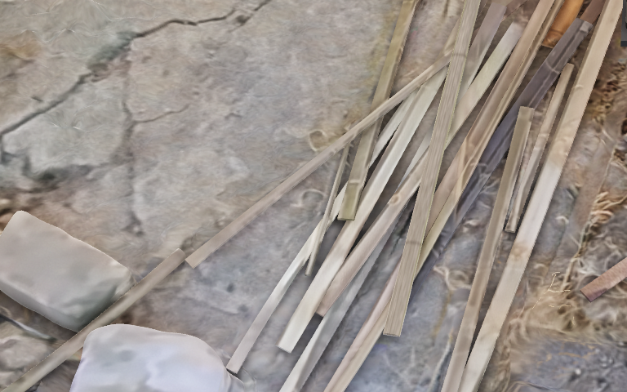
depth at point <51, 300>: 2.30 metres.
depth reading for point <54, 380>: 2.25 metres.
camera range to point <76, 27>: 2.64 metres.
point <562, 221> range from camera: 2.32 metres.
